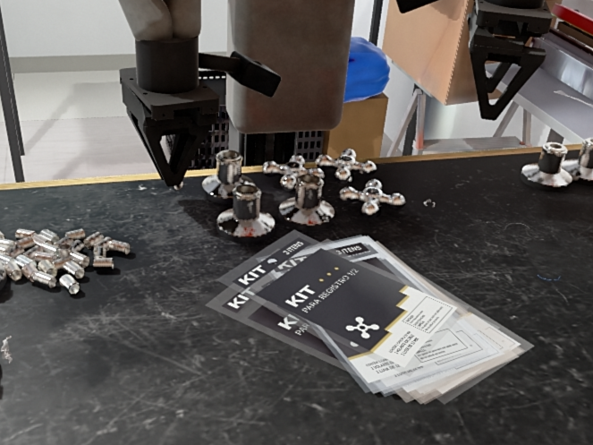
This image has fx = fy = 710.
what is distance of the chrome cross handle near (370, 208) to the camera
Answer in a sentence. The distance between the lens and the chrome cross handle near (370, 208) is 710 mm.
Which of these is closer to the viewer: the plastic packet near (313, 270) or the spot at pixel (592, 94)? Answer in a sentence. The plastic packet near (313, 270) and the spot at pixel (592, 94) differ in depth, and the closer of them is the plastic packet near (313, 270).
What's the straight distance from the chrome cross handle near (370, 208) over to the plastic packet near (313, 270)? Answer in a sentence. The real-world distance between the chrome cross handle near (370, 208) and the plastic packet near (313, 270) is approximately 117 mm.
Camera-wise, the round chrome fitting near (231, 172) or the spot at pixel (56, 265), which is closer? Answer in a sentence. Comparing how far the round chrome fitting near (231, 172) and the spot at pixel (56, 265) are from the camera, the nearer is the spot at pixel (56, 265).
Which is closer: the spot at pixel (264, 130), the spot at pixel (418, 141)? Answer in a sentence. Between the spot at pixel (264, 130) and the spot at pixel (418, 141), the one closer to the camera is the spot at pixel (264, 130).
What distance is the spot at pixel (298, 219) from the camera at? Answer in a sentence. From the lens, the spot at pixel (298, 219) is about 706 mm away.
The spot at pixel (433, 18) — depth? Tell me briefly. The spot at pixel (433, 18) sits 1996 mm from the camera.
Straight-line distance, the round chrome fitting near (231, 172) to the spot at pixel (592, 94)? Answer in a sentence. The 3D distance between the round chrome fitting near (231, 172) and the spot at pixel (592, 94) comes to 1115 mm.
